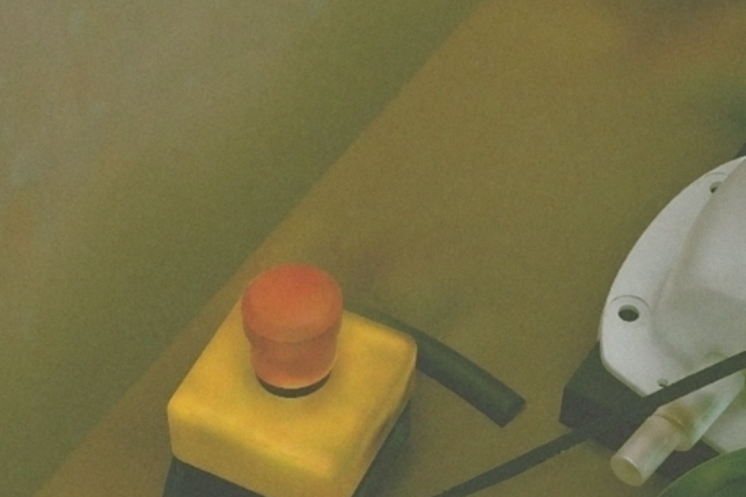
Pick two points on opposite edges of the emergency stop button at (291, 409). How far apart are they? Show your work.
Physical span ~ 9.0 cm
Edge pixels: (204, 350), (387, 474)
Apparent span = sqrt((387 - 204)**2 + (474 - 350)**2) = 221 px
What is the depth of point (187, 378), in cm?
66.8
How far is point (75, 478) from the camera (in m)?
0.72
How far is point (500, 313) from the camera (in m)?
0.76
